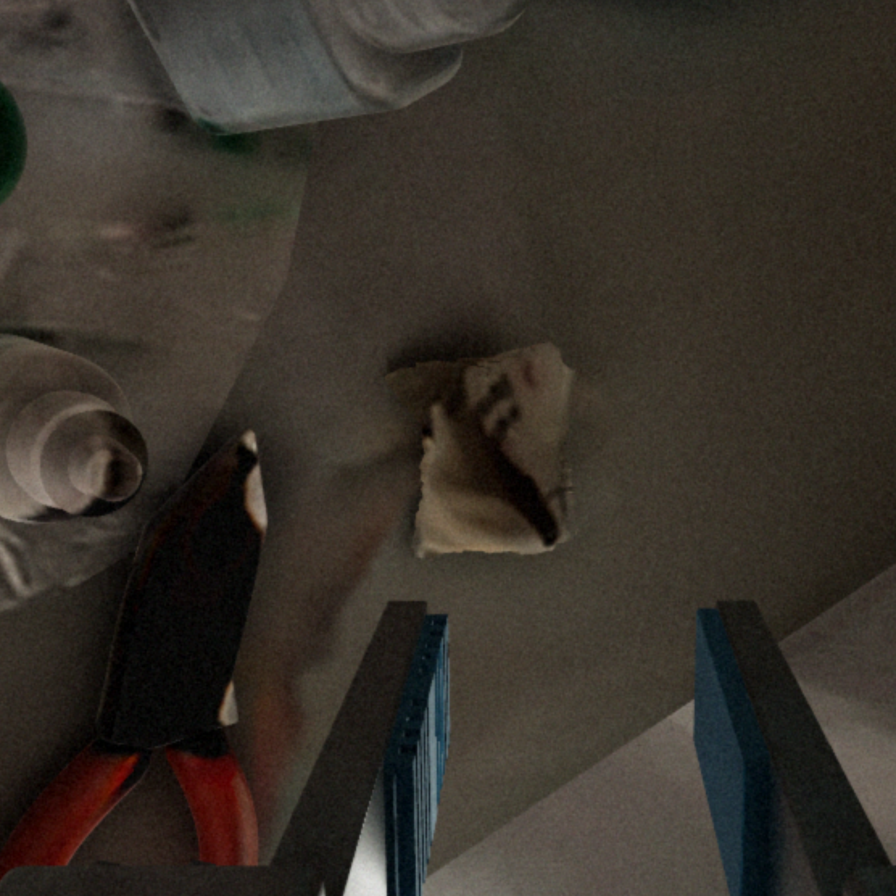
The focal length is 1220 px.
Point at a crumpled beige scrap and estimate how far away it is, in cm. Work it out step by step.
Position in the image: (490, 484)
Endpoints: (477, 357), (507, 551)
Apparent size = √((507 − 477)² + (551 − 357)²) = 196 px
Real size ≈ 4.0 cm
Depth = focal length × real size / apparent size = 1220 × 4.0 / 196 = 24.9 cm
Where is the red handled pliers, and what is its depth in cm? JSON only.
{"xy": [202, 551], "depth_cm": 21.8}
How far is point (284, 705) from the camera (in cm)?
24.4
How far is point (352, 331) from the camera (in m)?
0.243
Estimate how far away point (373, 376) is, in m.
0.247
